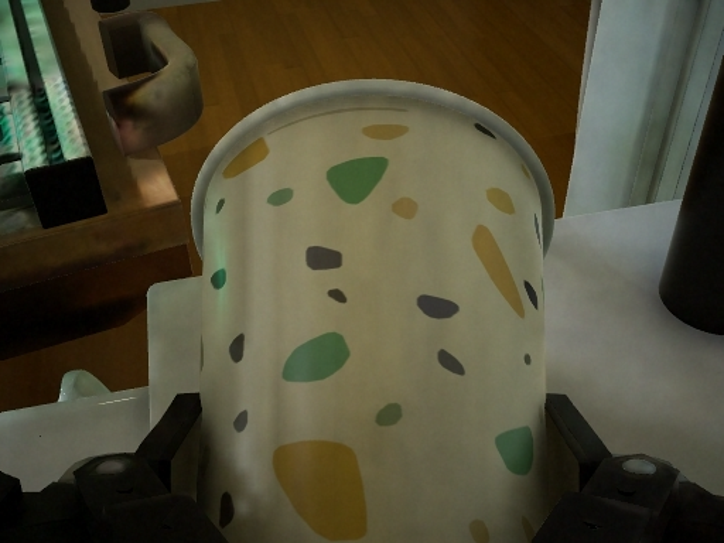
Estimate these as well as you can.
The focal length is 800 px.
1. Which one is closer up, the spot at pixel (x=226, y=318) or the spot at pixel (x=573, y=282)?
the spot at pixel (x=226, y=318)
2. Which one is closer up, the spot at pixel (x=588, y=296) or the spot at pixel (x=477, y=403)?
the spot at pixel (x=477, y=403)
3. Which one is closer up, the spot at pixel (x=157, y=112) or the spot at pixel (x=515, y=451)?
the spot at pixel (x=515, y=451)
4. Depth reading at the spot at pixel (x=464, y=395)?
137 mm
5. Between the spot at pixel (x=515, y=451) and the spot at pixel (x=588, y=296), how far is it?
156 mm
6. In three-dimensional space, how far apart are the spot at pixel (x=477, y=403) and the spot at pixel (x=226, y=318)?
53 mm
